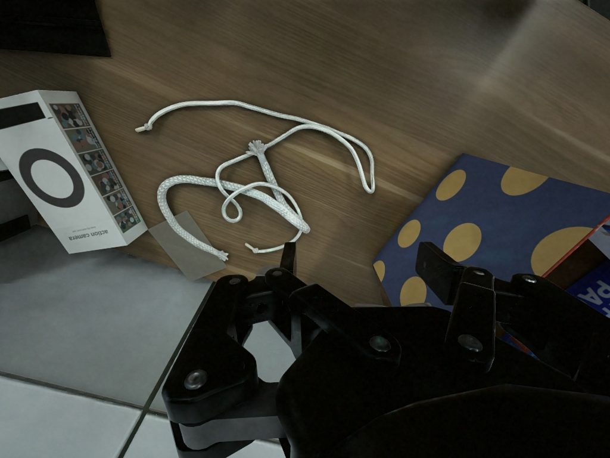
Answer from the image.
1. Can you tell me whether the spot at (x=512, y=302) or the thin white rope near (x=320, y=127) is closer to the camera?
The spot at (x=512, y=302)
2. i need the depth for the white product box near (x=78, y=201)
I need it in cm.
37.7 centimeters
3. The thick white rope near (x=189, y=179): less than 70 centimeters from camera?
Yep
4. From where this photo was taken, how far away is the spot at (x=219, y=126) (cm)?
37.7 centimeters
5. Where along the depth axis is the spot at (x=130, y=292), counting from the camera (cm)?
45.8 centimeters
